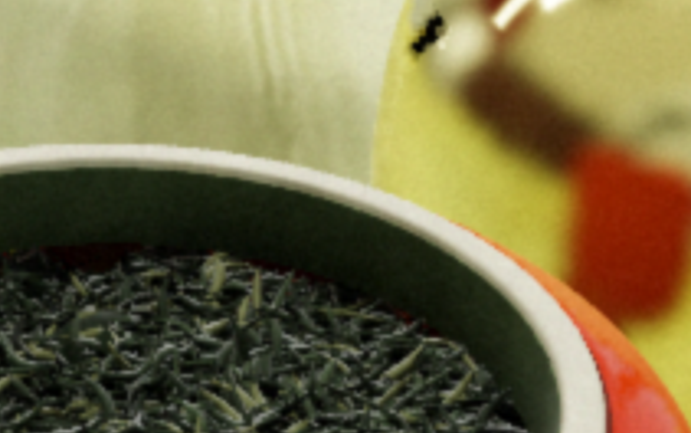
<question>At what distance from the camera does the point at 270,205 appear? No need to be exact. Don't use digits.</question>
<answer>twenty-one centimetres</answer>
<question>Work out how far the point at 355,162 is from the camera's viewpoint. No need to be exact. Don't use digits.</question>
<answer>forty-five centimetres</answer>
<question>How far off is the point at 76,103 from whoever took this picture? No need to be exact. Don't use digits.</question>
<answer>forty-six centimetres</answer>
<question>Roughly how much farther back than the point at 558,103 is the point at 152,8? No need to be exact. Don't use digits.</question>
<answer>twenty-four centimetres</answer>
